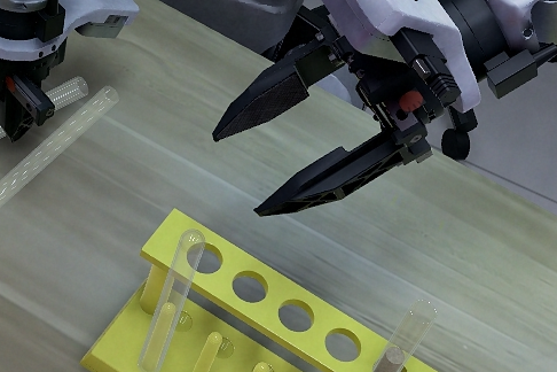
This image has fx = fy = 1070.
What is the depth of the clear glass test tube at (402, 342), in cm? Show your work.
Physical span ≈ 1.5 cm
Endpoints: (392, 335), (414, 351)
Span in the image = √((414 - 392)² + (351 - 335)²) = 27 px
Distance from the camera = focal length · physical span / span in the image = 1070 · 1.5 / 27 = 59.4 cm
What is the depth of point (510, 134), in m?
1.93
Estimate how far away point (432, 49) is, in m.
0.45
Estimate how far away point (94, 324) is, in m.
0.70
